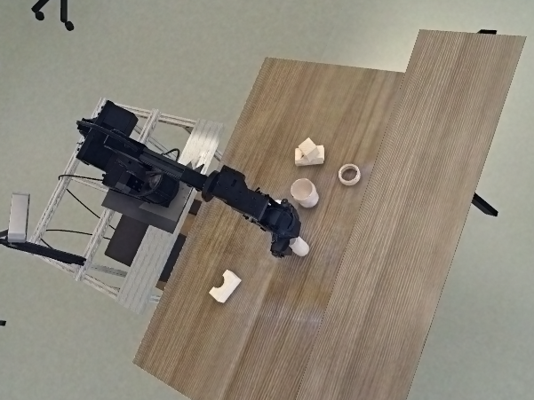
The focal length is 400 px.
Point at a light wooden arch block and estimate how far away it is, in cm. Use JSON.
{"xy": [226, 288], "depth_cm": 82.6}
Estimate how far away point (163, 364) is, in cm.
86.3
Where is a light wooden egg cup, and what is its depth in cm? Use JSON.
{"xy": [298, 188], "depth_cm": 82.5}
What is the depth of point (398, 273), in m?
0.61
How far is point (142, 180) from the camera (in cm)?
90.1
